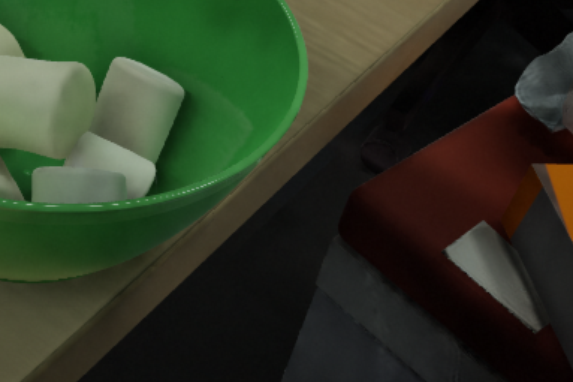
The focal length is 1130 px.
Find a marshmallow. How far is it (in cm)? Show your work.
Location: (33, 102)
Opposite edges: (24, 151), (32, 58)
Span in the image = √((32 − 24)² + (151 − 58)²) = 93 px
Actual span ≈ 2.8 cm
Depth = focal length × actual span ÷ span in the image = 1130 × 2.8 ÷ 93 = 34.0 cm
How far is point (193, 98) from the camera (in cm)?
38.4
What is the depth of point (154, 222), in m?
0.294
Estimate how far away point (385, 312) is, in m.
0.700
